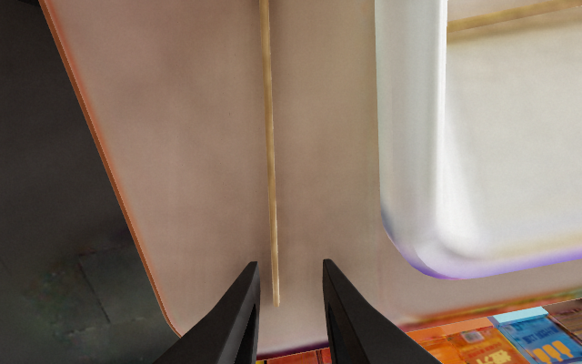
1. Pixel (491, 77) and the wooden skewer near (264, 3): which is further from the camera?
wooden skewer near (264, 3)
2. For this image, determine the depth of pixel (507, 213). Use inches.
1.7
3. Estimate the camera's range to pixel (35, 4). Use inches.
24.0
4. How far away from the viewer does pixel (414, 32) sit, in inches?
1.3
